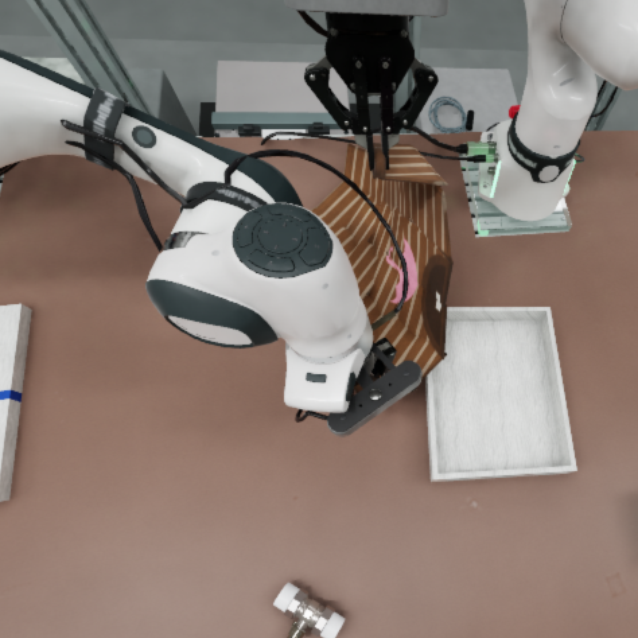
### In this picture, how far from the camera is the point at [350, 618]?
0.544 metres

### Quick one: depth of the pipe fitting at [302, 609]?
0.541 metres

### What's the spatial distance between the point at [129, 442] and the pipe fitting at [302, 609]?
0.357 metres

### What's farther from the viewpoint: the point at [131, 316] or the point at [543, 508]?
the point at [131, 316]

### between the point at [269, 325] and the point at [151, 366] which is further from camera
the point at [151, 366]

